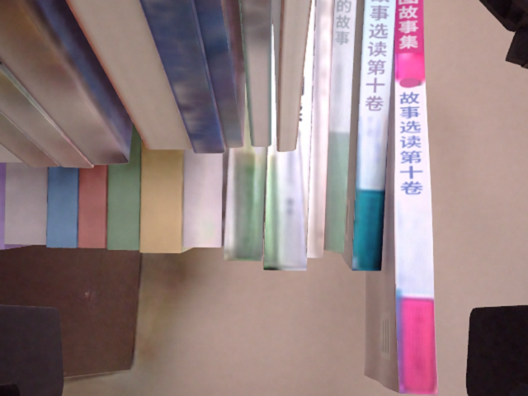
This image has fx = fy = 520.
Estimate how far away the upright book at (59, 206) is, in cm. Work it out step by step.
Physical span ~ 1.7 cm
Edges: (47, 206), (78, 206)
Span in pixels = 78 - 47 = 31 px
Distance = focal length * physical span / span in pixels = 520 * 1.7 / 31 = 28.5 cm
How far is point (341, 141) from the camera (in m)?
0.276
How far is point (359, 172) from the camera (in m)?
0.277
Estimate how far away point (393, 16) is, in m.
0.273
